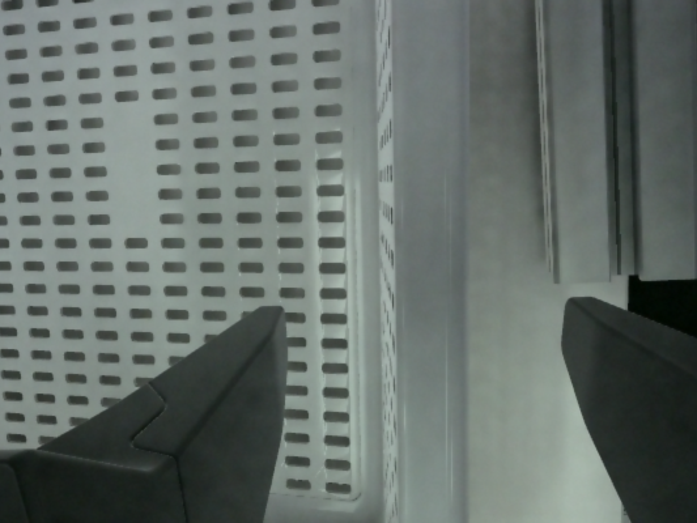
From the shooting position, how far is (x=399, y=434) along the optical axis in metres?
0.139

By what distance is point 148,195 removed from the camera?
25.5 cm

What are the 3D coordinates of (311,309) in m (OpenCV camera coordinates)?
(-0.014, 0.018, 0.245)

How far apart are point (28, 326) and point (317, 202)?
0.137 m

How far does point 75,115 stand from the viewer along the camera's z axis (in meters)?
0.258

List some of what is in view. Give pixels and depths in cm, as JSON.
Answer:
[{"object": "white plastic basket", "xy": [425, 63], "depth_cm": 12.7}]

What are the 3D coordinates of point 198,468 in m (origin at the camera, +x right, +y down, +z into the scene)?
(-0.015, 0.021, 0.067)

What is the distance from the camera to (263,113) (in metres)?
0.240

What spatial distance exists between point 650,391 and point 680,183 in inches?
4.72

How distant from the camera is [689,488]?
76mm

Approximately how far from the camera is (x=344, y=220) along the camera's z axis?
238 millimetres

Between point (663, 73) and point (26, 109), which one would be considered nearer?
point (663, 73)

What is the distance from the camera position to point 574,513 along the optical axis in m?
0.242

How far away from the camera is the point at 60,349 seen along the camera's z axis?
27.3 centimetres

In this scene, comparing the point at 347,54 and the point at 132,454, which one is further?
the point at 347,54

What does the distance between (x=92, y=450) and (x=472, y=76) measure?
0.200 meters

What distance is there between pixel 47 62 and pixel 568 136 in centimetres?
19.9

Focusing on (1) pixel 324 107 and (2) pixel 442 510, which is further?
(1) pixel 324 107
